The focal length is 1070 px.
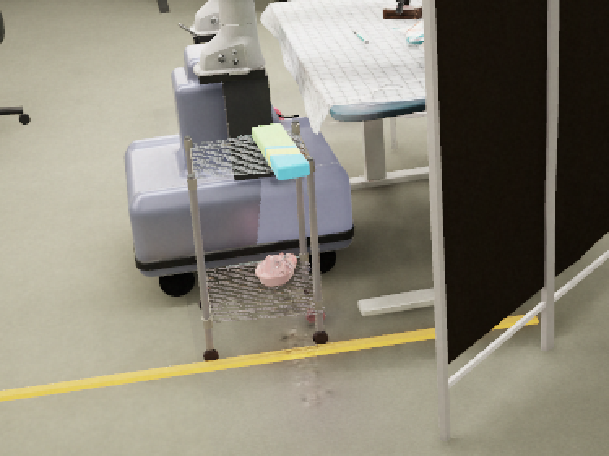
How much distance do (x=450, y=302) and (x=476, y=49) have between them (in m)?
0.613

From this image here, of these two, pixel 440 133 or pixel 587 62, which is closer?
pixel 440 133

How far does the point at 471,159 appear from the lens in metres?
2.536

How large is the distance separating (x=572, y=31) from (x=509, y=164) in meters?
0.414

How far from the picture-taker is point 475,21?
241.7 cm

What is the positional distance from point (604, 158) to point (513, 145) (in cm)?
56.8

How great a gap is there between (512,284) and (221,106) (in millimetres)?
1152

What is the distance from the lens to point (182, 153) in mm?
3564

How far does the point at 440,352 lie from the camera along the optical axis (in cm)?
261.8

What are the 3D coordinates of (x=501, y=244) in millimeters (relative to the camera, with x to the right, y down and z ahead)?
(502, 41, 2739)

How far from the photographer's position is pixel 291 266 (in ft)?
10.783

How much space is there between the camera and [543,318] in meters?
3.030

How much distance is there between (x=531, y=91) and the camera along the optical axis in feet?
8.821

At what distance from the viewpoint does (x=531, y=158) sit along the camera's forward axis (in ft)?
9.071

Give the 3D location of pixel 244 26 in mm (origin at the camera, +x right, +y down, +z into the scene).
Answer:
(-181, -607, 3208)

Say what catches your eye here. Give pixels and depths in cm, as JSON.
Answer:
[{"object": "wire trolley", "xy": [304, 257], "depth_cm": 342.3}, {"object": "green cyan block", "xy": [298, 166], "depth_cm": 288.6}]

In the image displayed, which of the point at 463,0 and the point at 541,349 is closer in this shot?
the point at 463,0

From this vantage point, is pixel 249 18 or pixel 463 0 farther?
pixel 249 18
